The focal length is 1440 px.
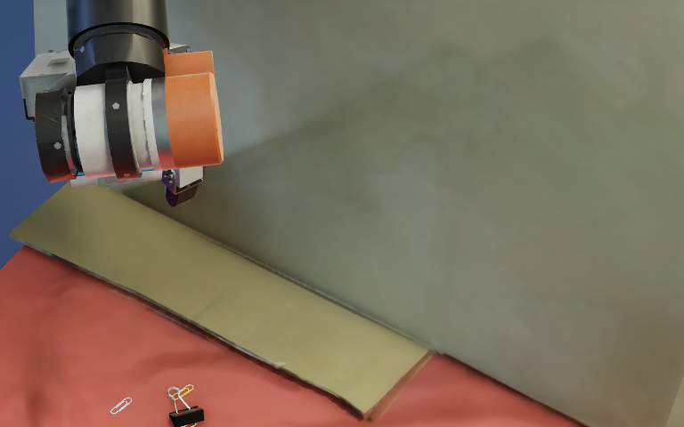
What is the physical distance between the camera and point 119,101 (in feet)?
3.40

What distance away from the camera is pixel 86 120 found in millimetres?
1035

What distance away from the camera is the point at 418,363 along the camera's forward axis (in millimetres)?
1491

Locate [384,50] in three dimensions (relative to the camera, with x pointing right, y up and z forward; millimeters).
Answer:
(40, 153, 1349)

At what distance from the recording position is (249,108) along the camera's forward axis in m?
1.48

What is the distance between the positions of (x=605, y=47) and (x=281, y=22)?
0.34m

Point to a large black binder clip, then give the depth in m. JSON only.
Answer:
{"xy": [190, 418], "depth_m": 1.393}

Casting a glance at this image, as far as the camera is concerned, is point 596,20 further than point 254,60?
No

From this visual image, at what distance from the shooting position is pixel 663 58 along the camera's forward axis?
47.01 inches

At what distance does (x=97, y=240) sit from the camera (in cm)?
158.3

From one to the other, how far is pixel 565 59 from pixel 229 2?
14.23 inches

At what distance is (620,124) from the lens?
4.097 ft

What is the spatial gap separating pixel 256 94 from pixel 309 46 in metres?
0.10

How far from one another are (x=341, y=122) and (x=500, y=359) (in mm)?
292

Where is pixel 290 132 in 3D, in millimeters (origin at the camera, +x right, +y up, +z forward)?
(-52, 82, 1468)

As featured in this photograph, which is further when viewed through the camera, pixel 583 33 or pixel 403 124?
pixel 403 124

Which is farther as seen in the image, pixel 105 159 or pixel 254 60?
pixel 254 60

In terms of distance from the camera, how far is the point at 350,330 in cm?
151.5
